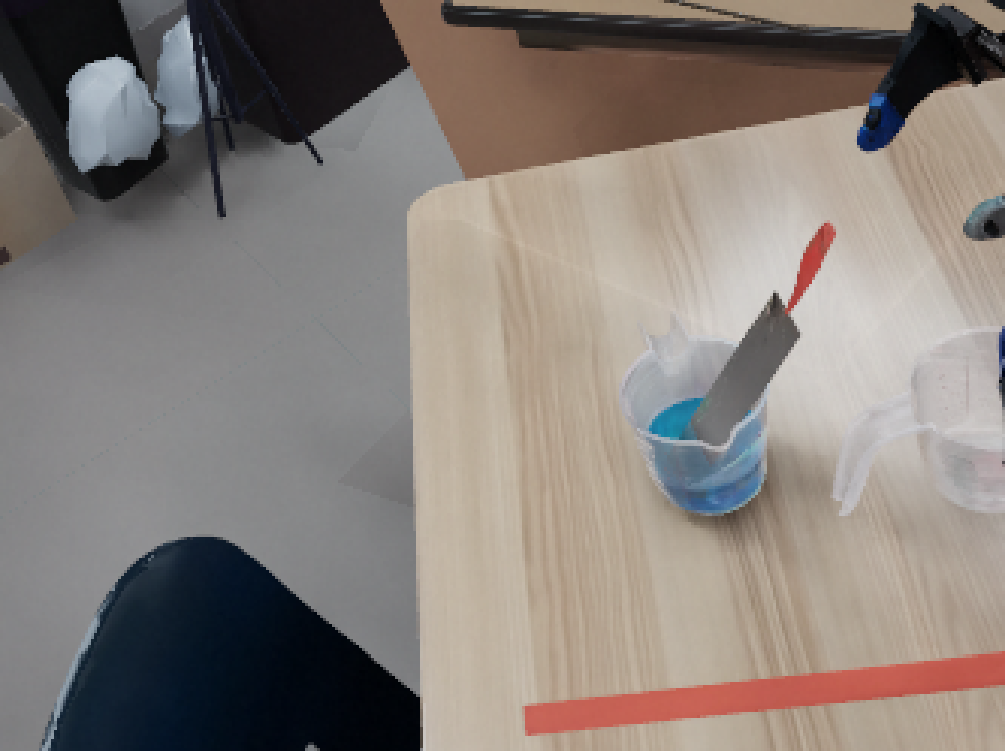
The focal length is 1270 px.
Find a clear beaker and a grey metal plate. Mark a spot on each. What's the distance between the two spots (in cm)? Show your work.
Clear beaker: pixel (680, 363), depth ~ 85.3 cm
Grey metal plate: pixel (756, 348), depth ~ 80.0 cm
Offset in the image plane ~ 3.6 cm
Depth offset = 85.3 - 80.0 = 5.3 cm
Total distance = sqrt(offset in the image plane**2 + depth offset**2) = sqrt(3.6**2 + 5.3**2) = 6.4 cm
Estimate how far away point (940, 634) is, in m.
0.744
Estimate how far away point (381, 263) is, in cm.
225.8
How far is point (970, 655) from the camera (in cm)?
73.1
